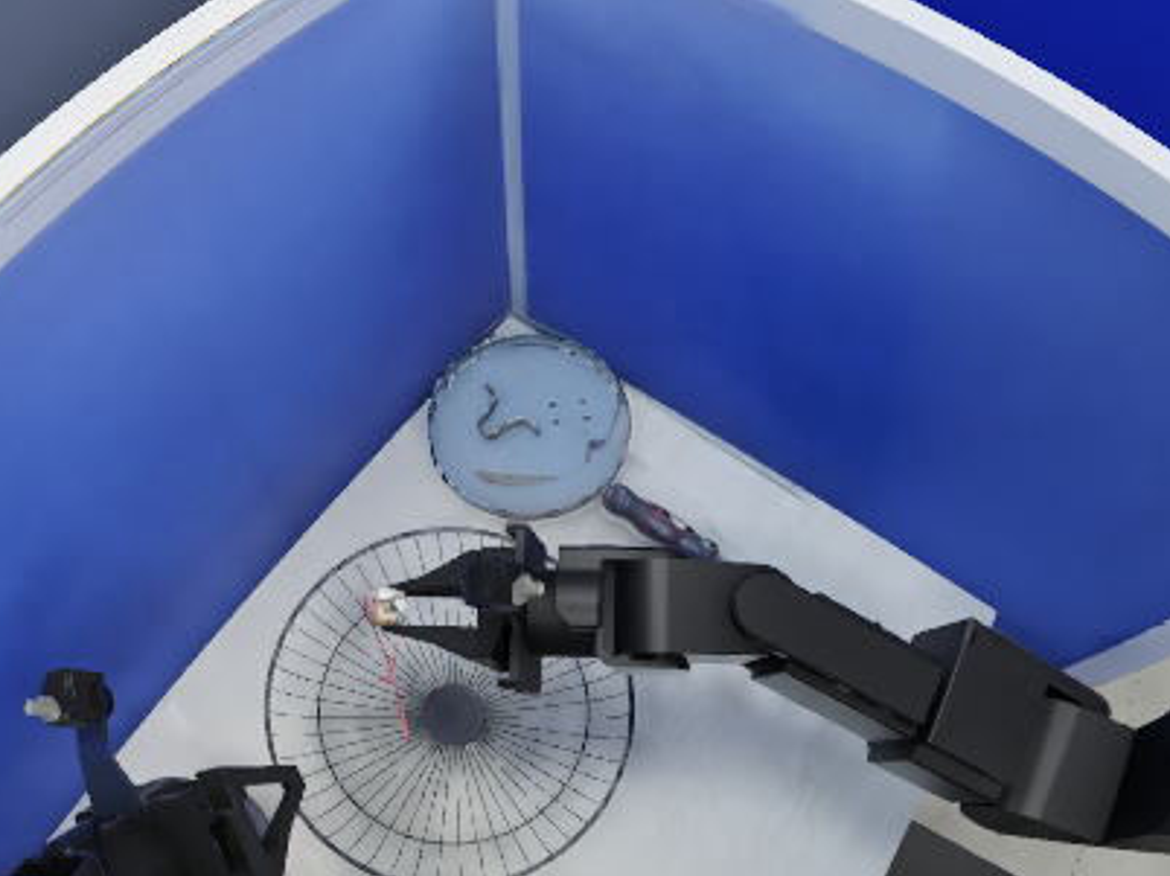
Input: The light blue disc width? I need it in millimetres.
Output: 201
